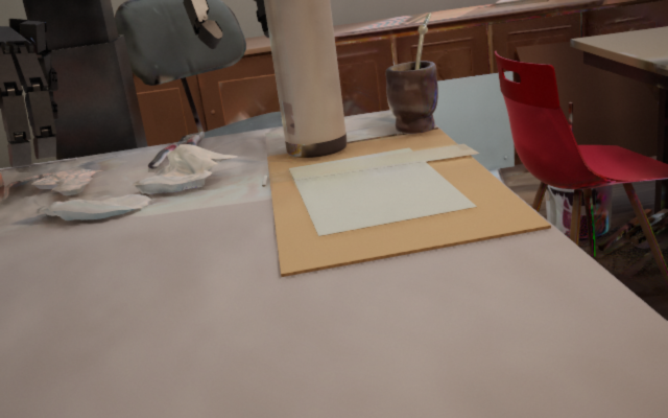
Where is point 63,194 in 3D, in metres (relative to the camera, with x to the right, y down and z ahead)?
(-0.353, -0.018, 0.952)

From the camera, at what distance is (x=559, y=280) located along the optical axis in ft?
1.84

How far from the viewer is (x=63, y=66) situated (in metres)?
1.23

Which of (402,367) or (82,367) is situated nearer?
(402,367)

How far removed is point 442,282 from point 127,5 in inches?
55.72

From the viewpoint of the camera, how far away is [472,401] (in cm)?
43.0

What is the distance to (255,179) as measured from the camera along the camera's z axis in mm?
922

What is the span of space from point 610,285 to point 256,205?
0.41m

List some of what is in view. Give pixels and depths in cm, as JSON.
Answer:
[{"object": "red chair", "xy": [537, 114], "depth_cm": 207.5}, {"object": "tall cylindrical container", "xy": [290, 30], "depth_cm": 90.9}, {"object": "crumpled tissue", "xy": [62, 183], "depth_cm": 95.7}, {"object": "tan board", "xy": [511, 211], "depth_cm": 70.0}, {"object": "off-white paper sheet", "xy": [352, 195], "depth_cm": 79.7}]

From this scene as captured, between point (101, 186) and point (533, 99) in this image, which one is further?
point (533, 99)

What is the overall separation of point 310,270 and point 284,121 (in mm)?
381

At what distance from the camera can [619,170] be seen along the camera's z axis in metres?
2.30

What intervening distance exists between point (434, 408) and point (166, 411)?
0.17 m

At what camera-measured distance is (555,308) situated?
1.711ft

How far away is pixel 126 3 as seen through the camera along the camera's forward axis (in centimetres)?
175.6

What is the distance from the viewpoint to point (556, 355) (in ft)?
1.52

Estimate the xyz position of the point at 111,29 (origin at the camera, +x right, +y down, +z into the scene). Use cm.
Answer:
(-39.1, -31.4, 128.0)
